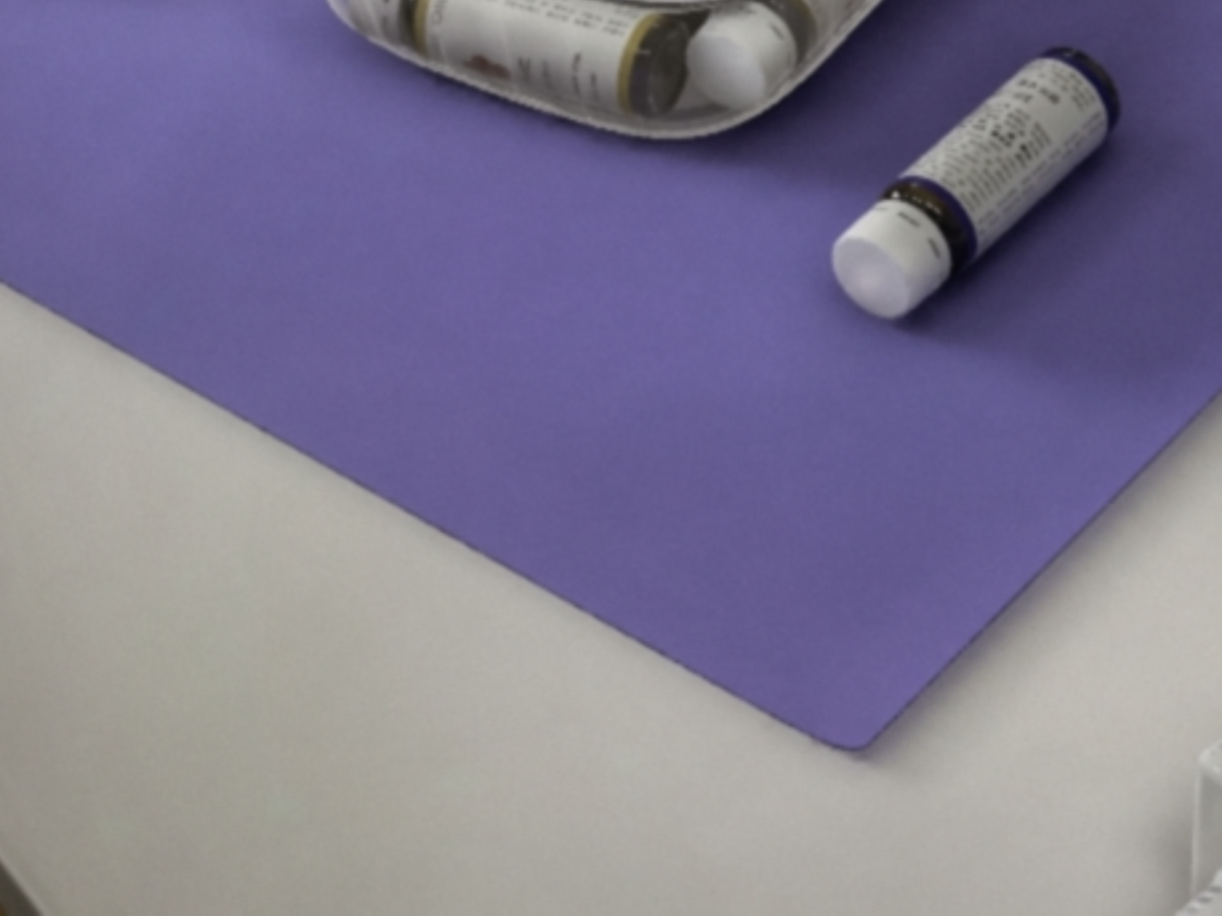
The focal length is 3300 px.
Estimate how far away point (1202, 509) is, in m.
0.658
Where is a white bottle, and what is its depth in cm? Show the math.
Location: (1050, 134)
Opposite edges: (970, 114), (1042, 196)
Size in the image = √((1042 - 970)² + (196 - 114)²) = 109 px
Physical size ≈ 2.4 cm
Depth = focal length × physical size / size in the image = 3300 × 2.4 / 109 = 72.7 cm
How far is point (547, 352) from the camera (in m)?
0.691
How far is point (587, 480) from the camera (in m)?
0.663
